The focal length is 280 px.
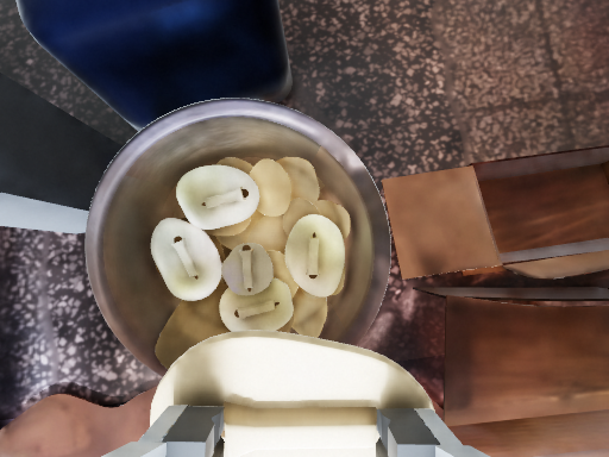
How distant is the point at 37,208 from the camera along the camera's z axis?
37.4 centimetres

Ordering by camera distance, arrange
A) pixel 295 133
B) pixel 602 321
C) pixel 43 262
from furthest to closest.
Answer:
1. pixel 43 262
2. pixel 602 321
3. pixel 295 133

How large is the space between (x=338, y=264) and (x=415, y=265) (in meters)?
0.169

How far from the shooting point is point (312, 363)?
7.4 centimetres

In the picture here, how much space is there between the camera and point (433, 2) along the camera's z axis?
1.996ft

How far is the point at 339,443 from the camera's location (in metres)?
0.075

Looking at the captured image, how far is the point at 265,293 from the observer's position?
0.309 meters

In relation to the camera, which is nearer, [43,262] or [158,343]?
[158,343]

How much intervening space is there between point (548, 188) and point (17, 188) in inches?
32.90

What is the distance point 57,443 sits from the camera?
0.515 metres

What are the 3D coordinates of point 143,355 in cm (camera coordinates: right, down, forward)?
(-14.9, 11.7, 26.2)

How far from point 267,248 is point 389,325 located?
332 mm

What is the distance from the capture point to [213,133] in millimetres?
270

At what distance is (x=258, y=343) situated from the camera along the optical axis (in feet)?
0.237

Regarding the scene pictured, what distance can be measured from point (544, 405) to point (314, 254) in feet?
1.429

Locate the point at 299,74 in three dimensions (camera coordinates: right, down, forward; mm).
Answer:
(-11, -323, 595)

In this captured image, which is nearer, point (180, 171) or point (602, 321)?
point (180, 171)
